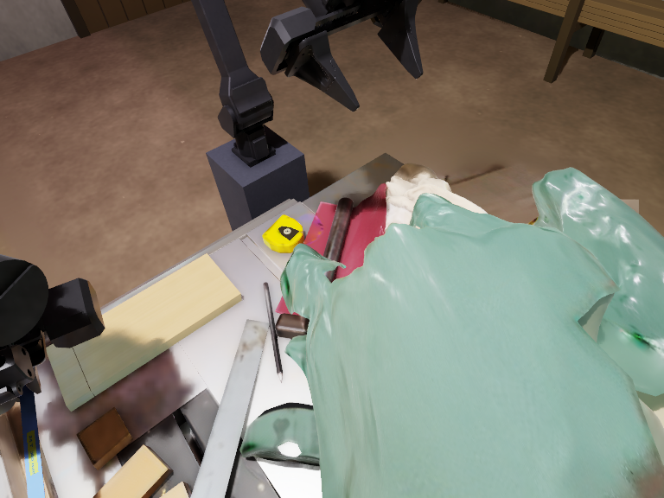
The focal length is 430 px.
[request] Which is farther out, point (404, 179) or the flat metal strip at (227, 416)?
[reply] point (404, 179)
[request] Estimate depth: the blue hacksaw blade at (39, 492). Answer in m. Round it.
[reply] 0.36 m
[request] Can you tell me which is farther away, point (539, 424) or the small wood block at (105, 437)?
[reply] the small wood block at (105, 437)
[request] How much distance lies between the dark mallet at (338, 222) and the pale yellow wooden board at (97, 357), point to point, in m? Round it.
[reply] 0.38 m
